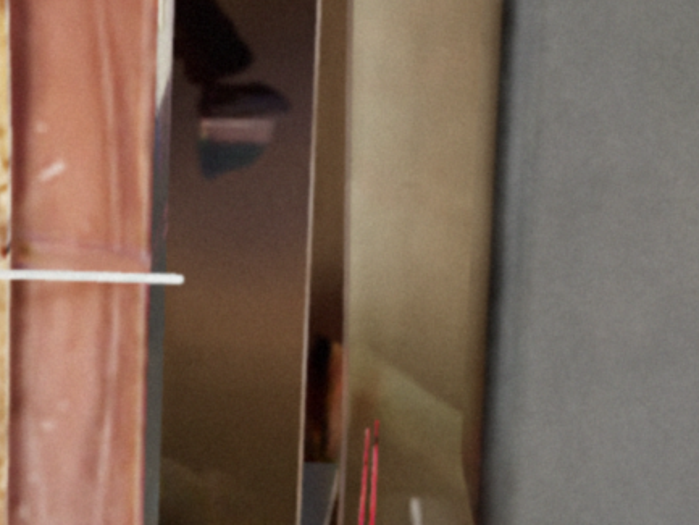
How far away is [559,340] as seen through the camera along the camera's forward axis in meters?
0.795

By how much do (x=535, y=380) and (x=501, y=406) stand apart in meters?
0.024

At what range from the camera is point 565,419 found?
2.621 ft

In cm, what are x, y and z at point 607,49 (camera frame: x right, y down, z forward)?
(14.1, -11.7, 77.9)

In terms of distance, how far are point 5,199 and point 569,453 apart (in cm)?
58.9

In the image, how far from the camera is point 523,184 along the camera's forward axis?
0.788m

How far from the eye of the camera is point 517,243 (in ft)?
2.597

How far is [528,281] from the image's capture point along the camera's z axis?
0.792 m

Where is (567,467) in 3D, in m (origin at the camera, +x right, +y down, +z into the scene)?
(0.124, 0.116, 0.801)

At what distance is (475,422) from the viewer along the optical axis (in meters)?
0.862

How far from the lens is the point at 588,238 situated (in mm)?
789

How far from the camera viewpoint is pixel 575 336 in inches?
31.27
